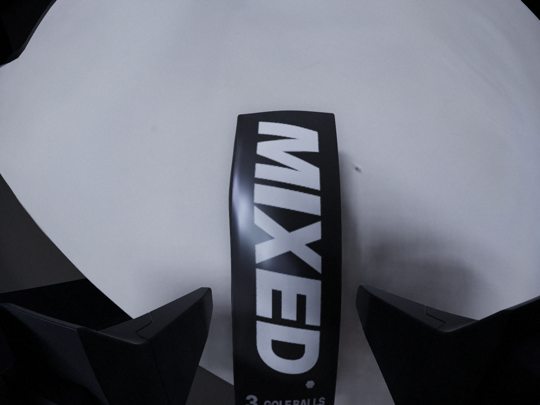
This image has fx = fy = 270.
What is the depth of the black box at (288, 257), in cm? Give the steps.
Physical size: about 4.0 cm
Edge pixels: (230, 259), (342, 257)
Size in pixels = sqrt((342 - 230)^2 + (259 - 257)^2) = 112 px
Distance = focal length * physical size / size in pixels = 270 * 4.0 / 112 = 9.6 cm
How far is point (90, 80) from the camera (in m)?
0.145
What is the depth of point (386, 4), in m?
0.160
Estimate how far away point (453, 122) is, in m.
0.146
